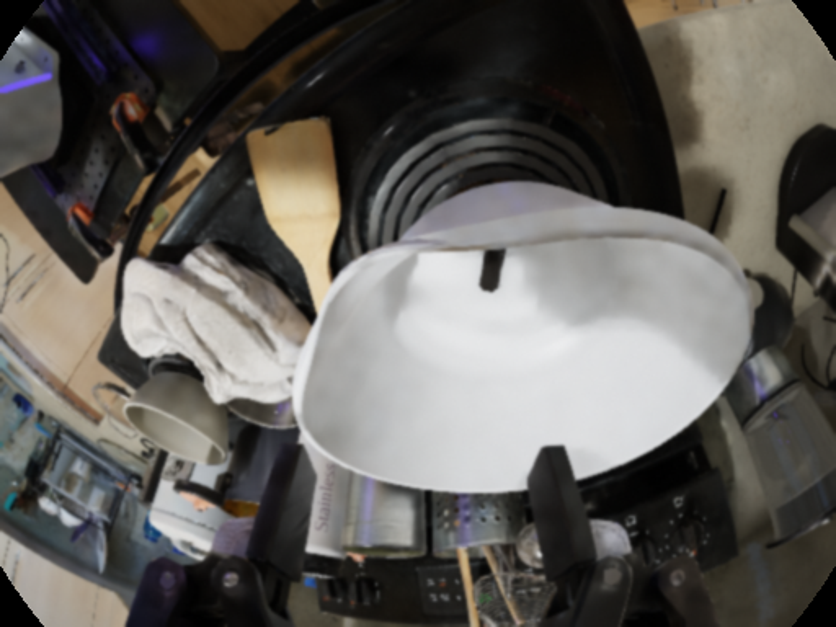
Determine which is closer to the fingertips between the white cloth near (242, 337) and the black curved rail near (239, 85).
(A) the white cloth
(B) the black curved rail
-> (A) the white cloth
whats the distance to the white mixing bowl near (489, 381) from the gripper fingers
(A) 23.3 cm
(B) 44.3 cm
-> (A) 23.3 cm
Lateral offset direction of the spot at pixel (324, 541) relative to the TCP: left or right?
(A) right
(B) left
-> (B) left
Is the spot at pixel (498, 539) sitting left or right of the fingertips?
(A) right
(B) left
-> (A) right
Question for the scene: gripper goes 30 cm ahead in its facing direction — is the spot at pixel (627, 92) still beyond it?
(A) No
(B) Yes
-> (A) No
